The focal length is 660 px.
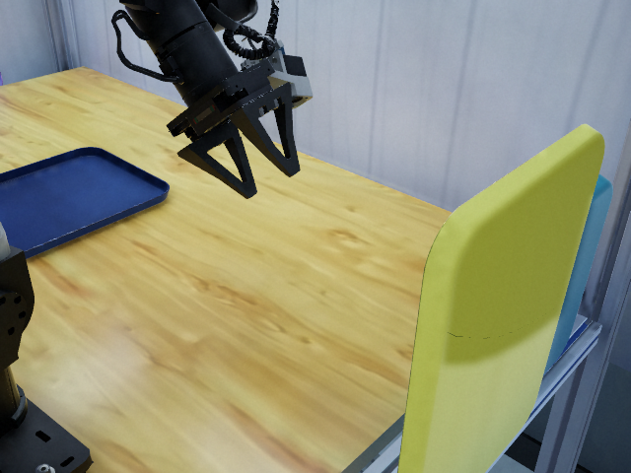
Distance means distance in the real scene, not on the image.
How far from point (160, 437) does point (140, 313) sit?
0.554 ft

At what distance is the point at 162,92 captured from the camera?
1.227 metres

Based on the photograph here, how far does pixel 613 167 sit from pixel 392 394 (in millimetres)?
349

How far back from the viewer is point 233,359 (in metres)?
0.618

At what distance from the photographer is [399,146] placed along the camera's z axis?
2.916ft

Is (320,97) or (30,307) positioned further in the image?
(320,97)

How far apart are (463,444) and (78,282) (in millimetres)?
452

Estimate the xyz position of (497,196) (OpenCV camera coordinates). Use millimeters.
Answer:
(101, -22, 365)

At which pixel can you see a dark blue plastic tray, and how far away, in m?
(53,196), 0.882 m

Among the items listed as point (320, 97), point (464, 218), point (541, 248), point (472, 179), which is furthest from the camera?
point (320, 97)

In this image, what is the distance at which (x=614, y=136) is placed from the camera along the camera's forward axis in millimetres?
689

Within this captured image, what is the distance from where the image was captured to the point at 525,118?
29.54 inches

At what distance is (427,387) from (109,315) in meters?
0.397

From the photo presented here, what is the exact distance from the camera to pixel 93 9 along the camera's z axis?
1293 millimetres

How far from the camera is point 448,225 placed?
0.343 m

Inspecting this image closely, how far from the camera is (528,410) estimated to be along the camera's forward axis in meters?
0.591

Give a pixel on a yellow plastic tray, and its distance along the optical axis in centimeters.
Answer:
(516, 252), 40.3 centimeters

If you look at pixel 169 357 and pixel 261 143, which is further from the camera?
pixel 169 357

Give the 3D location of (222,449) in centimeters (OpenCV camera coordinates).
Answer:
(-7.5, 17.1, 52.8)
